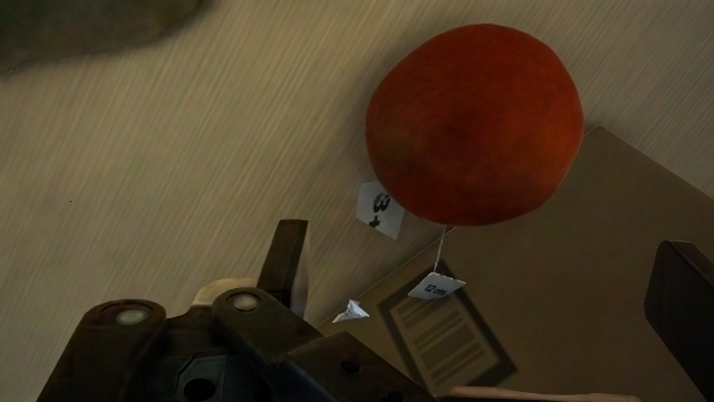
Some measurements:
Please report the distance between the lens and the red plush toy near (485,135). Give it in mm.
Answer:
The depth is 205 mm.
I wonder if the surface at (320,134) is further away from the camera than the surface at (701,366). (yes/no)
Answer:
Yes
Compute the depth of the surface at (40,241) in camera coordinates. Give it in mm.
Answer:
It's about 253 mm away.
